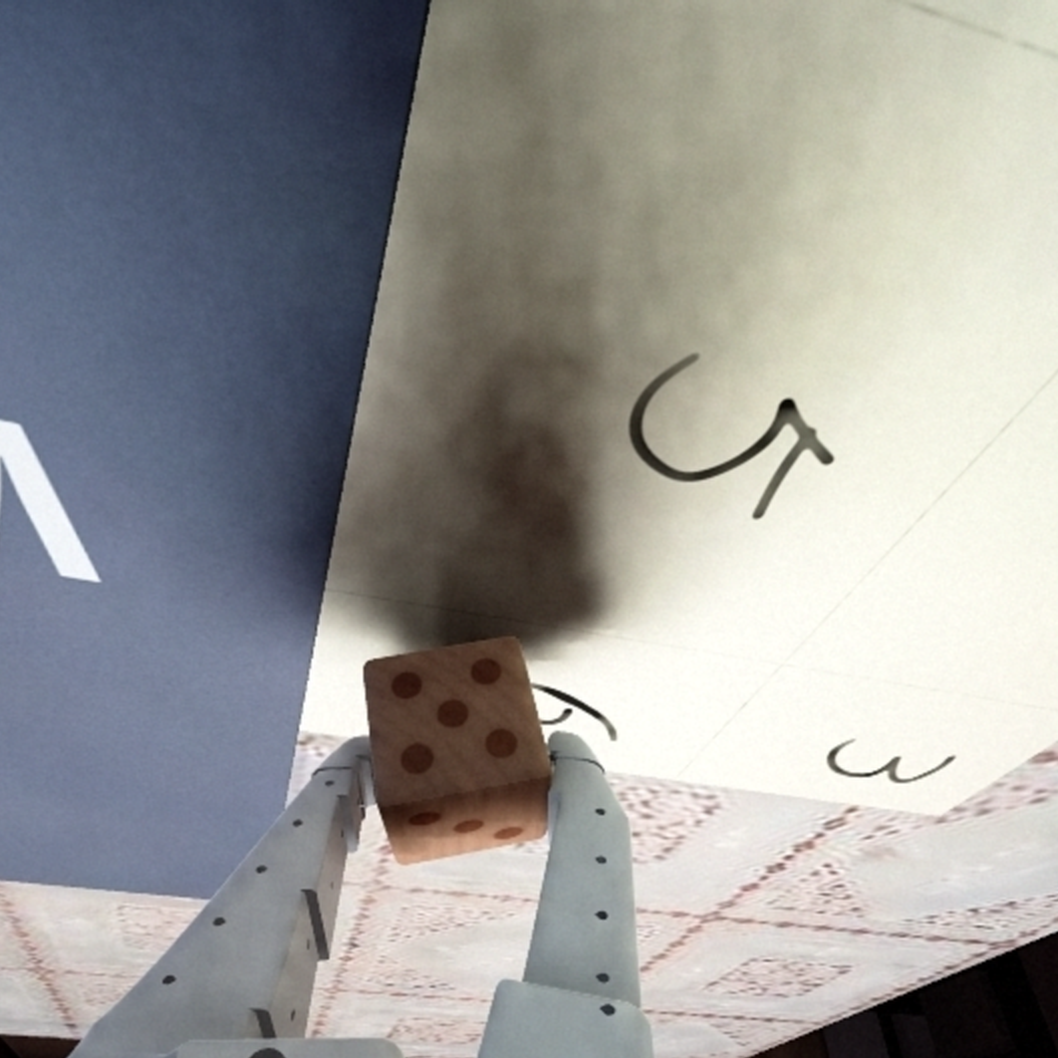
The width across the wooden cube works out to 29 millimeters.
